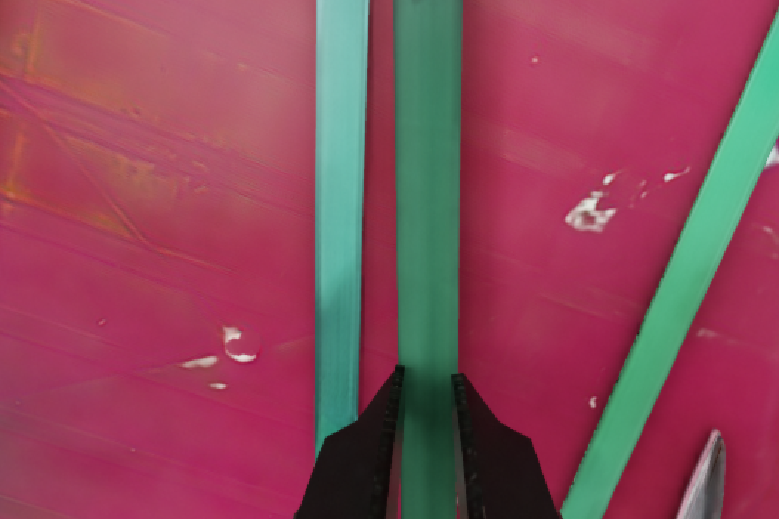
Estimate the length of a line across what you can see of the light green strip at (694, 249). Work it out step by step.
Physical size ≈ 1.7 cm
Edges: (677, 241), (720, 261)
Size in pixels = sqrt((720 - 677)^2 + (261 - 241)^2) = 47 px
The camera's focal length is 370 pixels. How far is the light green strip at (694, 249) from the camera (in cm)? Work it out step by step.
Depth = focal length * physical size / size in pixels = 370 * 1.7 / 47 = 13.4 cm
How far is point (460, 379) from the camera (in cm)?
9.6
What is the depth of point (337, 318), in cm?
13.1
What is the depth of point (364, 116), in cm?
11.9
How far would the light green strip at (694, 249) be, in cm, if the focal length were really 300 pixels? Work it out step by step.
Depth = focal length * physical size / size in pixels = 300 * 1.7 / 47 = 10.9 cm
